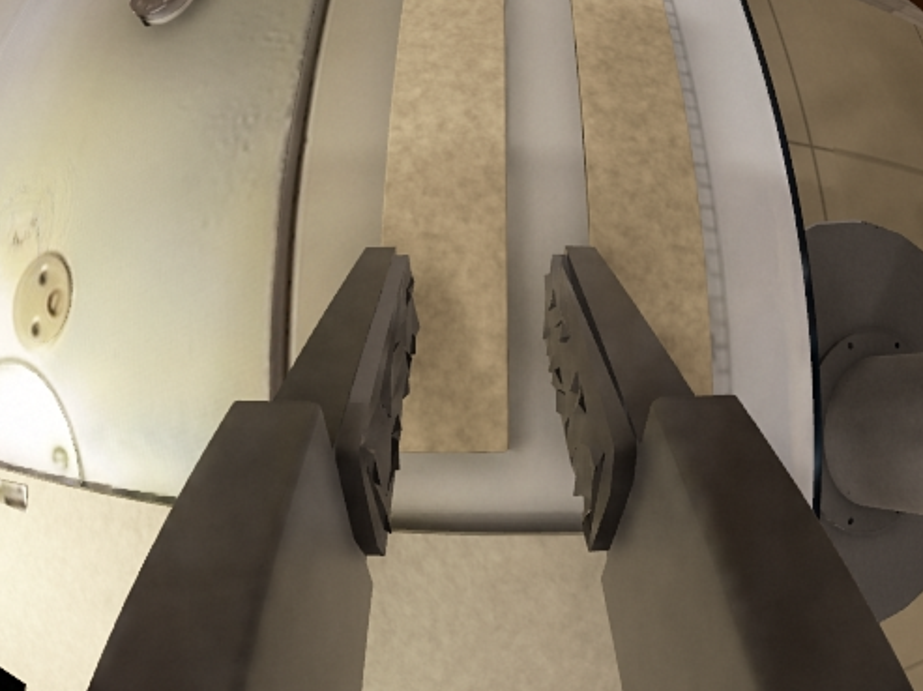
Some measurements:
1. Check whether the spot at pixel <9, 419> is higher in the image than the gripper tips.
no
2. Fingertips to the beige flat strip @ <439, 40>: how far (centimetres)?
6.7
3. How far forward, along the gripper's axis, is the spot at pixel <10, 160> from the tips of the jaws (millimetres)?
51
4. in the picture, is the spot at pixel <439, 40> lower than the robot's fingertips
no
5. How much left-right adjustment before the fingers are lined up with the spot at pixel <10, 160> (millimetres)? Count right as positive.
-140
